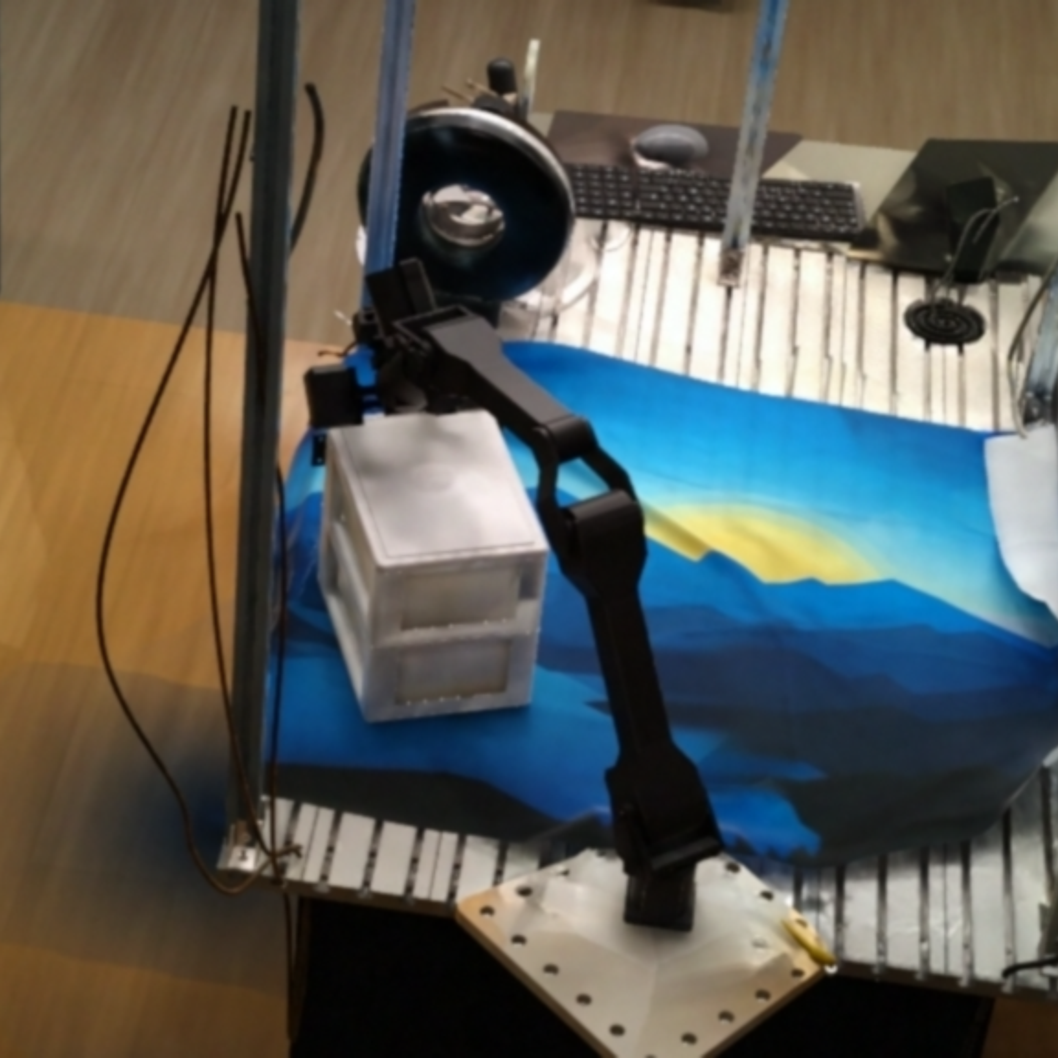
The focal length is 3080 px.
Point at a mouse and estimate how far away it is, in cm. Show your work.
Position in the image: (652, 140)
Edge pixels: (632, 144), (706, 144)
Size in the image = 706 - 632 = 74 px
Physical size ≈ 9.7 cm
Distance from the camera = focal length * physical size / size in the image = 3080 * 9.7 / 74 = 403.7 cm
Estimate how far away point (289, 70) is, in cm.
236.8
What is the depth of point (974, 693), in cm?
315.4
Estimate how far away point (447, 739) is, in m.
3.023
